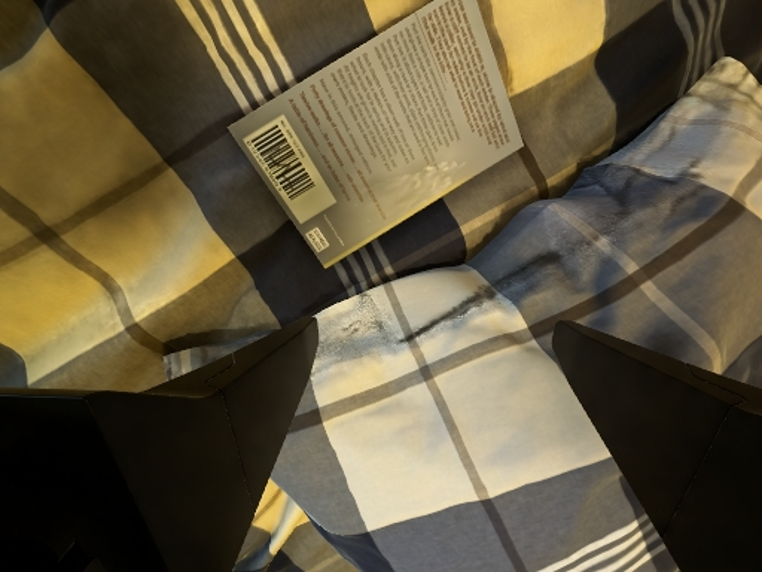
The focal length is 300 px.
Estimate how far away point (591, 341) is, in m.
0.085
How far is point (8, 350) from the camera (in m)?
0.197
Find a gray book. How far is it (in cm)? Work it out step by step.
Location: (340, 124)
Endpoints: (276, 198), (496, 62)
Size in pixels = sqrt((496 - 276)**2 + (198 - 62)**2) = 259 px
Actual size ~ 17.1 cm
Distance = focal length * actual size / size in pixels = 300 * 17.1 / 259 = 19.8 cm
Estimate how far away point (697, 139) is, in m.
0.213
